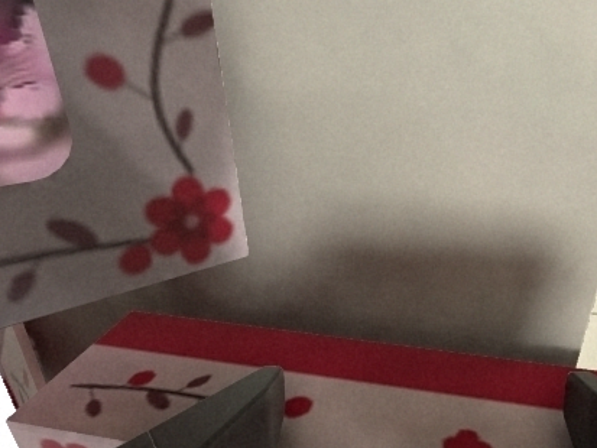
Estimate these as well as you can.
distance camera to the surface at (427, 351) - 0.126m
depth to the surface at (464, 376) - 0.116m
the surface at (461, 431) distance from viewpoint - 0.100m
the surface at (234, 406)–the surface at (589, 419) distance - 0.064m
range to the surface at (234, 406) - 0.085m
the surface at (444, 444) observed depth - 0.098m
